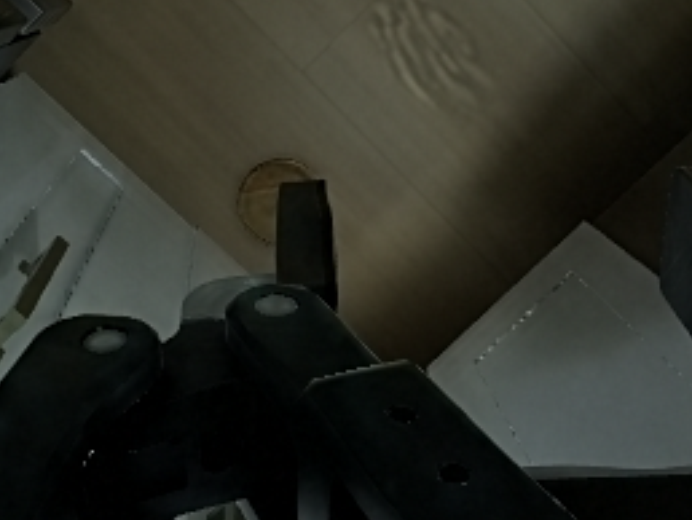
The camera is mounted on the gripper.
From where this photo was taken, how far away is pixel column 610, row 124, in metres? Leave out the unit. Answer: 1.241
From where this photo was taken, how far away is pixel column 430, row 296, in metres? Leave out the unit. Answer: 1.274
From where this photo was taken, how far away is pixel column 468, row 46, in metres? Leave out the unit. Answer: 1.200
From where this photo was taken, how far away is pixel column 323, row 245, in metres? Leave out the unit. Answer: 0.141
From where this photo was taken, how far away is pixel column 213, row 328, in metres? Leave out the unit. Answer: 0.128
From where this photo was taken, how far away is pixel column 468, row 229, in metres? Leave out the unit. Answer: 1.257
